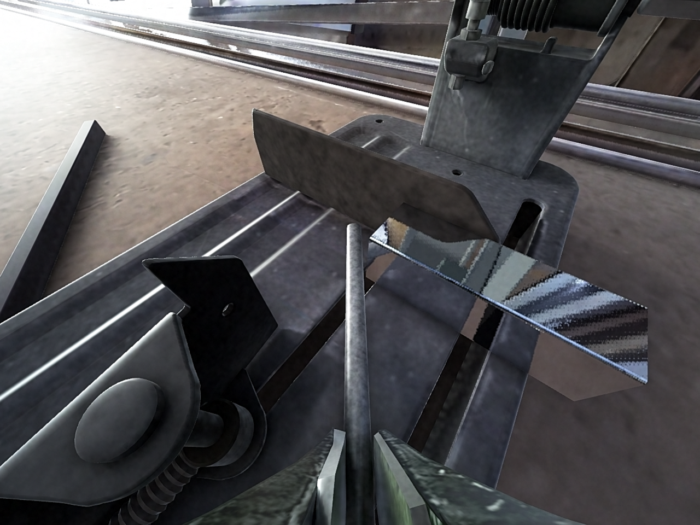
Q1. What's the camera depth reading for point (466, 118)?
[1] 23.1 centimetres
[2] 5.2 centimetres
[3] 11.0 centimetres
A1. [1]

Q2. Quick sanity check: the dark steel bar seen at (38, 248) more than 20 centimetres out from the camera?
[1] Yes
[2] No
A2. [1]

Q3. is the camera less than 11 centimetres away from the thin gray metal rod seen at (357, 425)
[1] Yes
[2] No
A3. [1]

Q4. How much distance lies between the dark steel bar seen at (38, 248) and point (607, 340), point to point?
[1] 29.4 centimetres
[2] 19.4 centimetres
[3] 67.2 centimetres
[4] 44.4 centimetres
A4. [4]

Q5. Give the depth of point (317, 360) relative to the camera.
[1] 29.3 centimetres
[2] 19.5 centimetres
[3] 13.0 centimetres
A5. [3]

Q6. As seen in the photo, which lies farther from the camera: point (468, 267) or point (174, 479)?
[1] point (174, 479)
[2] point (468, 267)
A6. [2]

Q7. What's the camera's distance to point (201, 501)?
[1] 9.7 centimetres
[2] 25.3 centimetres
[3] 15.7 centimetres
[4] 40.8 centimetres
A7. [1]

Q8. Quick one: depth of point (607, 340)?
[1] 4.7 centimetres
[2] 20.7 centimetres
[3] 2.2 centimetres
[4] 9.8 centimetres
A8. [4]

